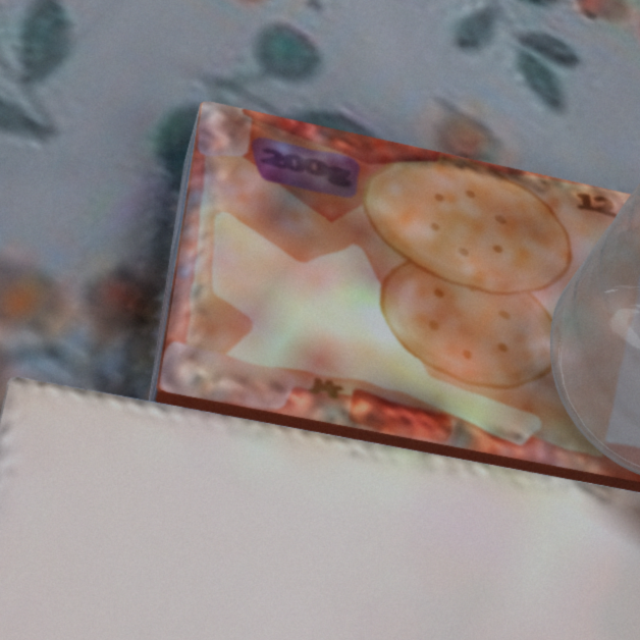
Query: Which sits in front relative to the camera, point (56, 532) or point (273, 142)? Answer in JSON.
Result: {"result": "point (56, 532)"}
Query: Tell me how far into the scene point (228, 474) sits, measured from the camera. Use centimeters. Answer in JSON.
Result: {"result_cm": 33.4}
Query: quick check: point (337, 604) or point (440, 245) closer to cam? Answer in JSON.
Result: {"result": "point (337, 604)"}
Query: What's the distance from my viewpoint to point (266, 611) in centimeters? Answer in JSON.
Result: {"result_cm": 32.0}
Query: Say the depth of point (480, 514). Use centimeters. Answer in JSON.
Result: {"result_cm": 34.3}
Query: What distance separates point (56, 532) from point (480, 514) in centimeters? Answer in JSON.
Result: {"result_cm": 9.9}
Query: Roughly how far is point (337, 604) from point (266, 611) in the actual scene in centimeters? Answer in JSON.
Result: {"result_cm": 1.6}
